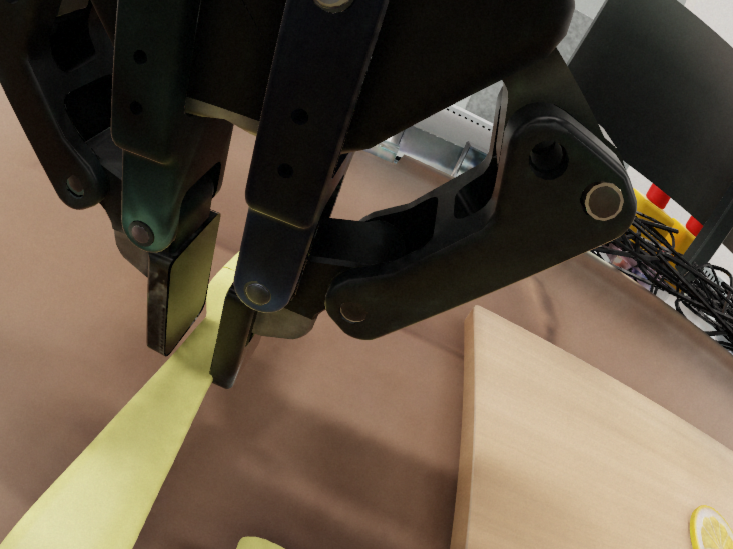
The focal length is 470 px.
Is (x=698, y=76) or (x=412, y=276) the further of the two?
(x=698, y=76)

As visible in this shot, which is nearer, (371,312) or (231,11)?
(231,11)

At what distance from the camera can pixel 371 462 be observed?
0.162m

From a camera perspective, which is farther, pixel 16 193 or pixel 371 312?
pixel 16 193

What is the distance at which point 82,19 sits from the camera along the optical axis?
3.01 inches

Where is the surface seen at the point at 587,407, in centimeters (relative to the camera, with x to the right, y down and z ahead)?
(12.3, 6.8, 22.9)

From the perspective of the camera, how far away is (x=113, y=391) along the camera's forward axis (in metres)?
0.138

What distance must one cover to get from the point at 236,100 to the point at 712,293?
75.2cm

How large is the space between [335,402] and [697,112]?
66.8 cm

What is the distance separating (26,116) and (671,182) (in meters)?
0.737

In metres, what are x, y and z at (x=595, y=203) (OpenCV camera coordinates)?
(0.034, -0.011, 0.062)

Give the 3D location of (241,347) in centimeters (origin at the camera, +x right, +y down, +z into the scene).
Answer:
(-2.9, 1.7, 10.5)

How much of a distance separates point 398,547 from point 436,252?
0.365 ft

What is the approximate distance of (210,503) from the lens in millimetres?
122

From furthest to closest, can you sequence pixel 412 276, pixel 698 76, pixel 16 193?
pixel 698 76
pixel 16 193
pixel 412 276

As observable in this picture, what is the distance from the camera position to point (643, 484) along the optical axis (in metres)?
0.197

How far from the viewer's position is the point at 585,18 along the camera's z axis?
0.928 meters

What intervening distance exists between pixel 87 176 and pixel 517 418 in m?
0.190

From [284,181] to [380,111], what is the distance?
17mm

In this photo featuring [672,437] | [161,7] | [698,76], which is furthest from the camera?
[698,76]

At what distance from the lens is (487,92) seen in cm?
110.6

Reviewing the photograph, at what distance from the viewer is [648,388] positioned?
31.5cm

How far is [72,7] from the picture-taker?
0.069 meters
